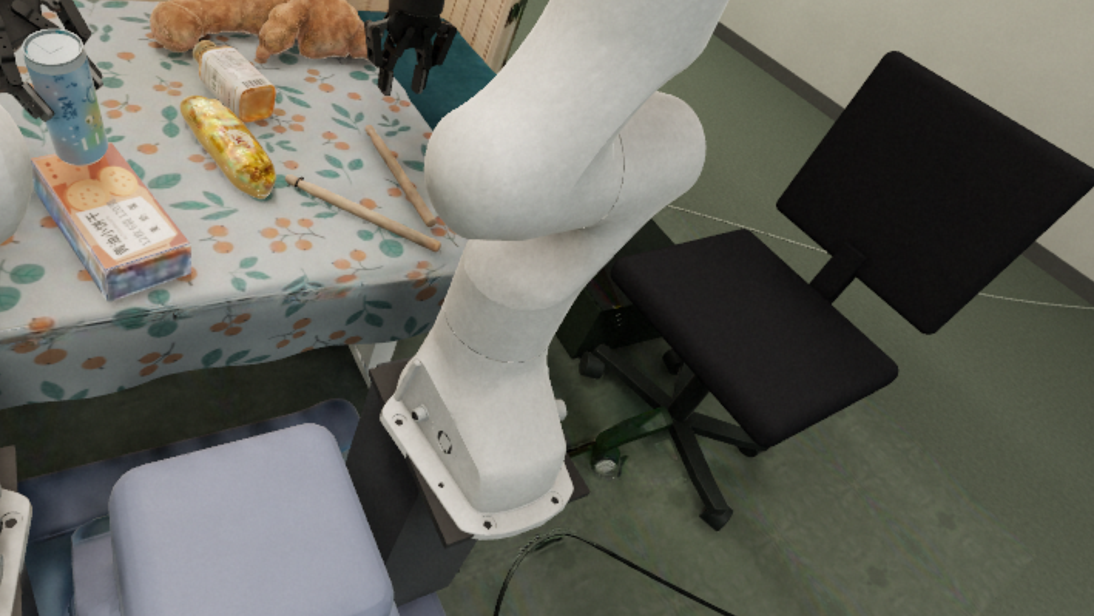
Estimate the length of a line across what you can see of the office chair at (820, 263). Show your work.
Real span ≈ 109.5 cm
Edge pixels: (589, 463), (997, 111)
Span in pixels = √((997 − 589)² + (463 − 111)²) = 539 px
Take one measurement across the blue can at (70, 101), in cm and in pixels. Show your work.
Real span ≈ 14.8 cm
Edge pixels: (46, 29), (91, 163)
Span in pixels = √((91 − 46)² + (163 − 29)²) = 141 px
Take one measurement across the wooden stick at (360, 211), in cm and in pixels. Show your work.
Real span ≈ 23.5 cm
Edge pixels: (285, 176), (439, 248)
Span in pixels = √((439 − 285)² + (248 − 176)²) = 170 px
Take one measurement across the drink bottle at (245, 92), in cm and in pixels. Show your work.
Real span ≈ 14.3 cm
Edge pixels: (203, 49), (269, 116)
Span in pixels = √((269 − 203)² + (116 − 49)²) = 94 px
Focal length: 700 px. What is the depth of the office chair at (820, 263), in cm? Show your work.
Depth = focal length × real span ÷ span in pixels = 700 × 109.5 ÷ 539 = 142.2 cm
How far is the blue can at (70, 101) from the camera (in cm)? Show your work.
Depth = focal length × real span ÷ span in pixels = 700 × 14.8 ÷ 141 = 73.5 cm
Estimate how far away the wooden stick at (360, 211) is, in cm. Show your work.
Depth = focal length × real span ÷ span in pixels = 700 × 23.5 ÷ 170 = 96.8 cm
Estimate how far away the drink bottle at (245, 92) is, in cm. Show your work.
Depth = focal length × real span ÷ span in pixels = 700 × 14.3 ÷ 94 = 106.5 cm
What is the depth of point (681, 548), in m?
1.56
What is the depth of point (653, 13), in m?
0.43
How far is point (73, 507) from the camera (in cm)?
96.7
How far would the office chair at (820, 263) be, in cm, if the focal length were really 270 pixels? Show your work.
Depth = focal length × real span ÷ span in pixels = 270 × 109.5 ÷ 539 = 54.9 cm
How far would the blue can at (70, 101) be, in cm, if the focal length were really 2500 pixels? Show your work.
Depth = focal length × real span ÷ span in pixels = 2500 × 14.8 ÷ 141 = 262.4 cm
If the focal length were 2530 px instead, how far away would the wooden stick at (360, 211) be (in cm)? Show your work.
Depth = focal length × real span ÷ span in pixels = 2530 × 23.5 ÷ 170 = 349.7 cm
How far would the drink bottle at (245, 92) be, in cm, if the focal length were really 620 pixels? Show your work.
Depth = focal length × real span ÷ span in pixels = 620 × 14.3 ÷ 94 = 94.3 cm
